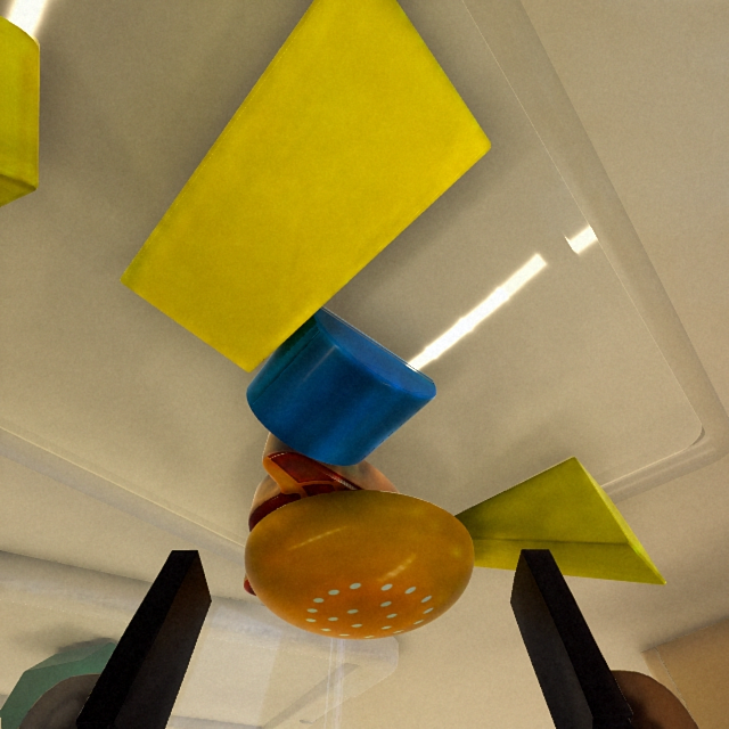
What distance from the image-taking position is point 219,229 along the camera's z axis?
2.39 inches

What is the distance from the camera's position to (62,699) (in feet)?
0.231

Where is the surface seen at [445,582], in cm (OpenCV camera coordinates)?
(2.3, 6.1, 10.4)

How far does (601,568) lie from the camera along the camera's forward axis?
4.22 inches

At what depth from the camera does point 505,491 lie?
0.122m

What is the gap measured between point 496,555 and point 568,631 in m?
0.048

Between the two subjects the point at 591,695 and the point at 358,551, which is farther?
the point at 358,551

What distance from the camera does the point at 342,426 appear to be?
0.085m

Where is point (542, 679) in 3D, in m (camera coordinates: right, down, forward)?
(0.041, 0.073, 0.087)

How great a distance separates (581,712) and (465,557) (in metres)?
0.039

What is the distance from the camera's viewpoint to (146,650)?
75 millimetres

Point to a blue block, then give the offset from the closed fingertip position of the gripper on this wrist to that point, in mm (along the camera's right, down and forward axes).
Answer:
[338, 376], offset (-4, -50, -36)

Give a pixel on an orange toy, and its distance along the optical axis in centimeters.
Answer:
(353, 549), 9.5 centimeters

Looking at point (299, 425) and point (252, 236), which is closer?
point (252, 236)

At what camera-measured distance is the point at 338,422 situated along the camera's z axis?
3.31 inches

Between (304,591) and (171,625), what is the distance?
0.105ft

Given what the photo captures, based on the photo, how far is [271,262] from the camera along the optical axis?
6.4cm

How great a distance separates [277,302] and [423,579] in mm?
82

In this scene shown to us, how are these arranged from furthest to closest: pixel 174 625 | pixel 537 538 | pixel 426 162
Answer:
pixel 537 538 > pixel 174 625 > pixel 426 162
